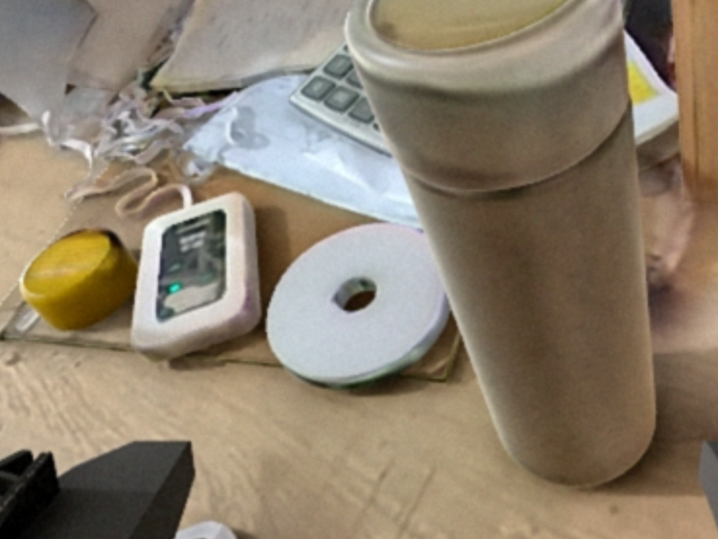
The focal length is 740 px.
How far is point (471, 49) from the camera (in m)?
0.144
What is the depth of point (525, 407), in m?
0.236
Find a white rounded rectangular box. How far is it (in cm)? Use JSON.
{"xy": [188, 303], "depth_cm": 36.4}
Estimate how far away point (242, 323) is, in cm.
35.4
